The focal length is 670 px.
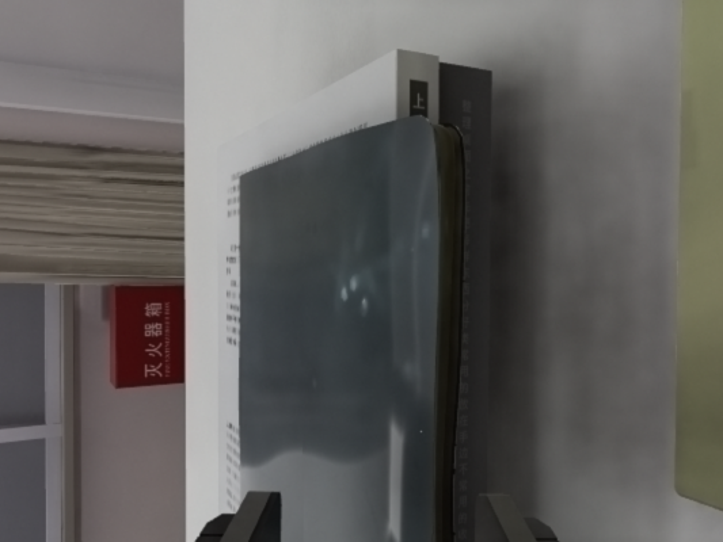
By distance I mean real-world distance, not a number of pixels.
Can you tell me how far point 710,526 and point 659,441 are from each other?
0.072 feet

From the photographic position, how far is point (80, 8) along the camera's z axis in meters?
1.207

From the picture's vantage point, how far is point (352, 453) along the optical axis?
0.595ft

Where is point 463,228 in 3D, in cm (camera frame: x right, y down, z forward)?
(2.5, -1.0, 16.1)

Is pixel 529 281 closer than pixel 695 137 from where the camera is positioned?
No

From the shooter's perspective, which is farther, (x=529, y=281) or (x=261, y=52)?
(x=261, y=52)

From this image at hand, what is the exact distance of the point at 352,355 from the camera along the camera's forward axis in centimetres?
18.2

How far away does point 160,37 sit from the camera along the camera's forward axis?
135.9cm

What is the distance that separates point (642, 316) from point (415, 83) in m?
0.086

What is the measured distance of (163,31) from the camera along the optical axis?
132.5 centimetres

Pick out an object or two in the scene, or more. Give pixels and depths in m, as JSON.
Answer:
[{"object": "thin book", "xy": [347, 224], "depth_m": 0.184}]

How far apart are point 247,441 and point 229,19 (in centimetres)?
36.4

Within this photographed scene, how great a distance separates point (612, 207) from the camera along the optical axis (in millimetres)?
180

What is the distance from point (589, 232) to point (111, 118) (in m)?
1.795

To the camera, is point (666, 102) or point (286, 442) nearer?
point (666, 102)

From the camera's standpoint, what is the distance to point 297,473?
0.221 metres

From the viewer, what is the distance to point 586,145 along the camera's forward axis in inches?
7.40

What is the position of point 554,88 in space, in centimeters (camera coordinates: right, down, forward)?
(5.8, -5.5, 20.0)
